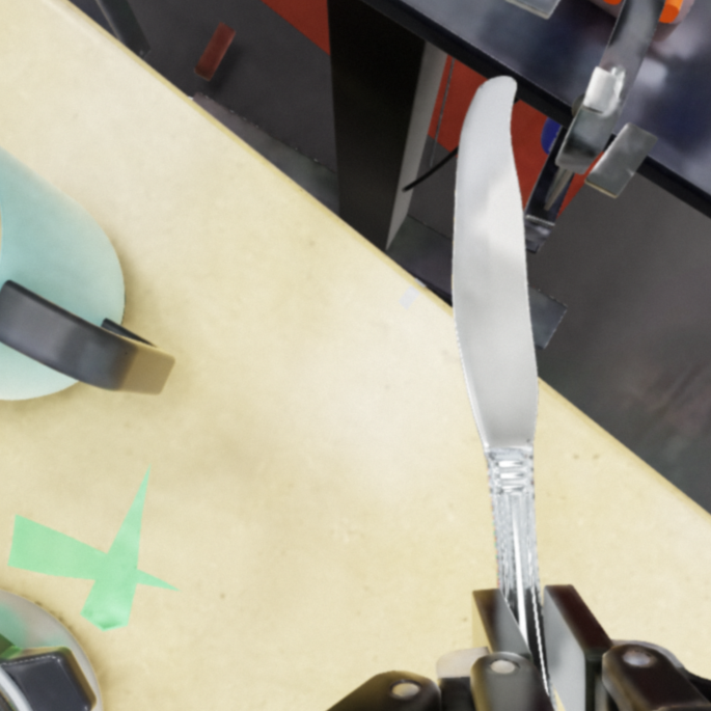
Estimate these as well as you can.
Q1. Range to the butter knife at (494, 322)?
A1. Around 18.3 cm.

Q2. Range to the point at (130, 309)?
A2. Around 29.7 cm.

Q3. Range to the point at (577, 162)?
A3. Around 26.7 cm.

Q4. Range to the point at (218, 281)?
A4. Around 29.7 cm.

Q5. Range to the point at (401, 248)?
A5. Around 96.2 cm.

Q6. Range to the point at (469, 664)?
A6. Around 12.1 cm.

